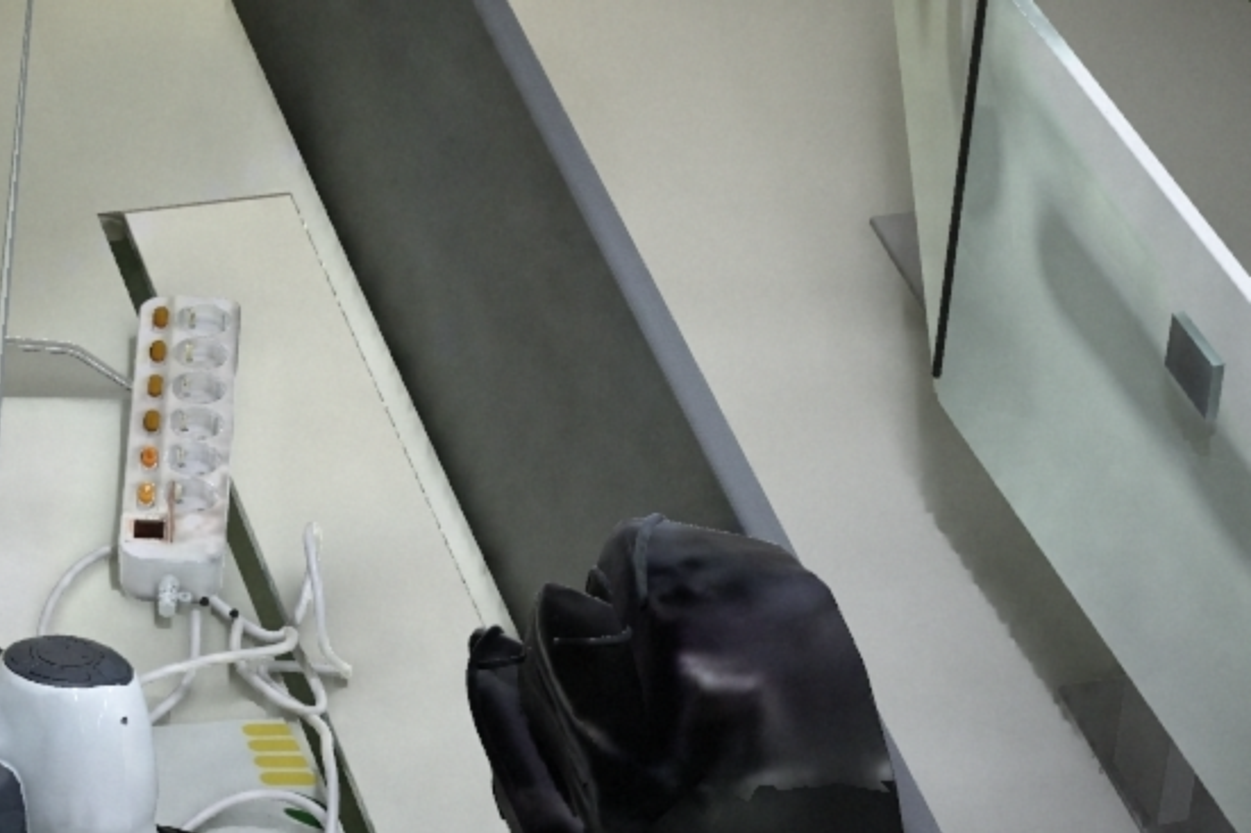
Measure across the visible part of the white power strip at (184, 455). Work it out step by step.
Actual size ≈ 7.3 cm
Edges: (127, 452), (231, 459)
Apparent size = sqrt((231 - 127)^2 + (459 - 452)^2) = 104 px
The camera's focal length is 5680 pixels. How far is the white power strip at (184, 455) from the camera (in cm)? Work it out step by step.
Distance from the camera = focal length * actual size / apparent size = 5680 * 7.3 / 104 = 398.7 cm
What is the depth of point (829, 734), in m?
3.126
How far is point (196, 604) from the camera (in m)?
3.898
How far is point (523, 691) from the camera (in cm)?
326.0
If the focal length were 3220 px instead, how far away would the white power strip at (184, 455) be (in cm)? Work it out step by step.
Distance from the camera = focal length * actual size / apparent size = 3220 * 7.3 / 104 = 226.0 cm
